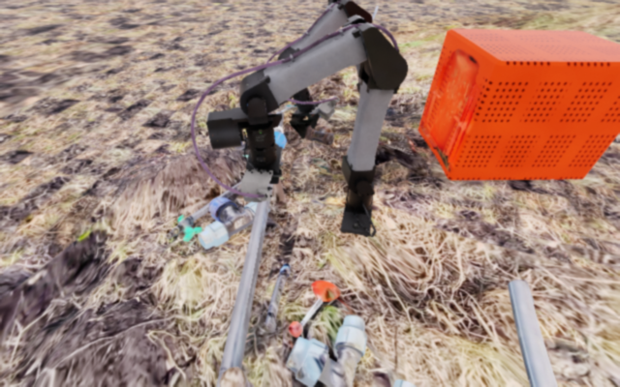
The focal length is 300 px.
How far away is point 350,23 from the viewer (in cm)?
53.9

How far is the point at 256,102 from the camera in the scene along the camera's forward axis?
53.0 centimetres

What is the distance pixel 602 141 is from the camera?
33.68 inches

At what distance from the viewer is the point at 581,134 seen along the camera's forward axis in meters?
0.838

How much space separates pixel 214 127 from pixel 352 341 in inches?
18.28

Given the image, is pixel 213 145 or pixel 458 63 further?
pixel 458 63

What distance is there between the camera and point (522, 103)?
2.512 feet

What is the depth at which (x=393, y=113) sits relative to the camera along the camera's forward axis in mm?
1353

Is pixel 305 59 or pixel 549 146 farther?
pixel 549 146

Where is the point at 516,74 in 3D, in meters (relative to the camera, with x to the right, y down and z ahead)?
(0.494, -0.283, 0.717)

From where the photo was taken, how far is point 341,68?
0.544 metres

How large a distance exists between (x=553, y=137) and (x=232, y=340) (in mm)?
967

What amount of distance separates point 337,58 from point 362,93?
0.105m

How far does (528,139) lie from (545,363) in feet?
1.967

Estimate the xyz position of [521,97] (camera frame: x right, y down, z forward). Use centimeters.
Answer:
(53.3, -24.3, 75.5)

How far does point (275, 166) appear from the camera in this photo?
0.667 meters

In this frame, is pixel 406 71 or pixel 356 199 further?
pixel 356 199
